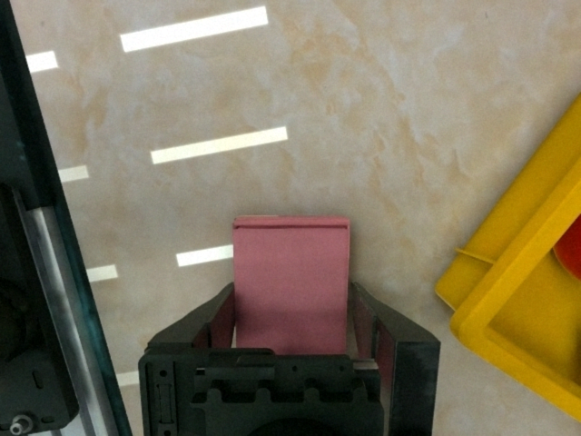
Find which of point (x=515, y=136) and point (x=387, y=104) is closer to the robot's fingertips.
The nearer one: point (x=387, y=104).
Distance, please: fingertips to point (x=115, y=272).
approx 14.7 cm
